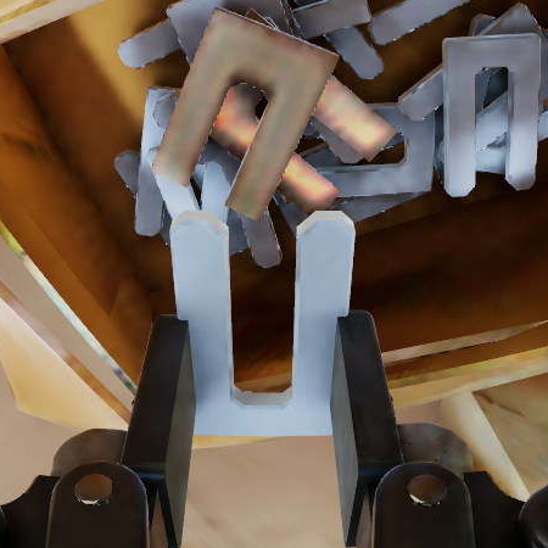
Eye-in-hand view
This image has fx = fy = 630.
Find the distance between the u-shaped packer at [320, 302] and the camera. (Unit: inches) Roughly 4.3 inches from the viewpoint.
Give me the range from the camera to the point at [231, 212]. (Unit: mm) It's roughly 208 millimeters from the lens.
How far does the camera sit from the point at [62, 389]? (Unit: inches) I'd estimate 6.6 inches.
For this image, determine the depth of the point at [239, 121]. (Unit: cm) Roughly 17.0 centimeters.
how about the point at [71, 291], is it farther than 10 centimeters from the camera yes
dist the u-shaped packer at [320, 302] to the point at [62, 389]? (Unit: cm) Best guess: 9.4 centimeters.
